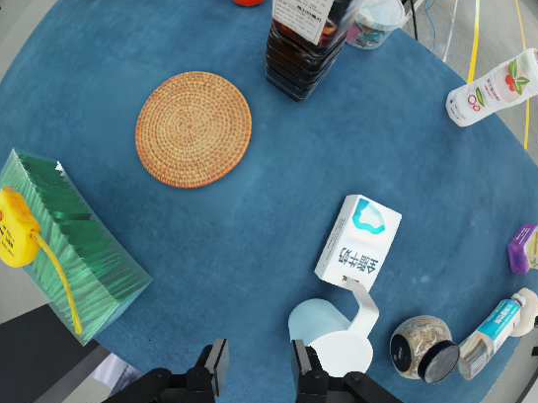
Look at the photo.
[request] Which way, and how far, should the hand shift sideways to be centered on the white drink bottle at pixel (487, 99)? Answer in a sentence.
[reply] For the fingers to line up with the white drink bottle at pixel (487, 99), the hand should shift 31.2 centimetres right.
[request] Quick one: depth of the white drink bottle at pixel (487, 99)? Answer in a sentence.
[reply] The white drink bottle at pixel (487, 99) appears at a camera distance of 23.9 centimetres.
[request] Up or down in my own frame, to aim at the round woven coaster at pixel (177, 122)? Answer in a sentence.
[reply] Aiming the end effector at the round woven coaster requires, in the camera image, a move up.
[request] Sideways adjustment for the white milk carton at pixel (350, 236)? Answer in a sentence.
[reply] The lateral shift required before the jaws line up with the white milk carton is 9.7 centimetres right.
